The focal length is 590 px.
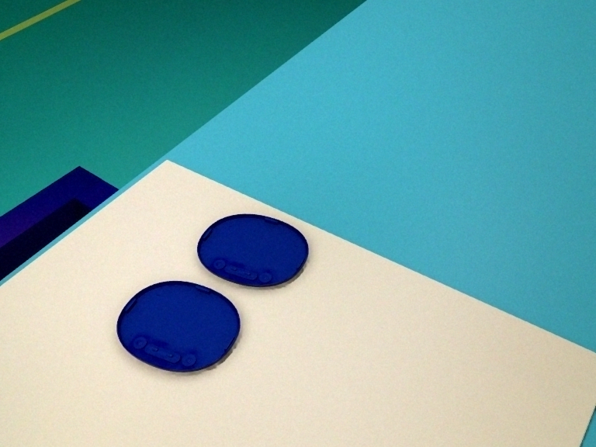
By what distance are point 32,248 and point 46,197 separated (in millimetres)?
88

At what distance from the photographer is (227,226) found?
445 millimetres

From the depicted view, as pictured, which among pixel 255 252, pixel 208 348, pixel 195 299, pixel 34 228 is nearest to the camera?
pixel 208 348

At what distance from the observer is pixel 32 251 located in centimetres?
93.9

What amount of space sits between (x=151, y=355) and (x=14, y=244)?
64.4 cm

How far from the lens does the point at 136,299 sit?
15.73 inches

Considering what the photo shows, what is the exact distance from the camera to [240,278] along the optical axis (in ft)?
1.34

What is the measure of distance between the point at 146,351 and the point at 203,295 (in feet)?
0.18

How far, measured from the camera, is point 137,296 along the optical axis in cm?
40.0

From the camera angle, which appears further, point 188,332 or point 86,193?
point 86,193

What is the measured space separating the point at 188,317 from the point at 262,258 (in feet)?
0.22

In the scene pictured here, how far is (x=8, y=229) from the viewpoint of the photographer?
0.92 m

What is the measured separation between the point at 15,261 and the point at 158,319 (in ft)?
2.10

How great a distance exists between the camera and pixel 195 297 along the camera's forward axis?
0.40 meters

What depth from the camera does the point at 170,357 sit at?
36.4 centimetres

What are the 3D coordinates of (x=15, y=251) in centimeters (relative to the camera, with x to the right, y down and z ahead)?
(-43.9, 4.3, 91.3)

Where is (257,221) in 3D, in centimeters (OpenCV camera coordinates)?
(-3.1, -0.1, 44.7)

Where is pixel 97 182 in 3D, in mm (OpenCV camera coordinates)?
(-336, -68, 987)

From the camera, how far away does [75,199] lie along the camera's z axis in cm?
96.4

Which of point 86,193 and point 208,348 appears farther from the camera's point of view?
point 86,193

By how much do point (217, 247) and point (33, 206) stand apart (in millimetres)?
642

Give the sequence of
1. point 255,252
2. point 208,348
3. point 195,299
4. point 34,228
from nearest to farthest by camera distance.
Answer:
point 208,348
point 195,299
point 255,252
point 34,228

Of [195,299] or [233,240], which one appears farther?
[233,240]
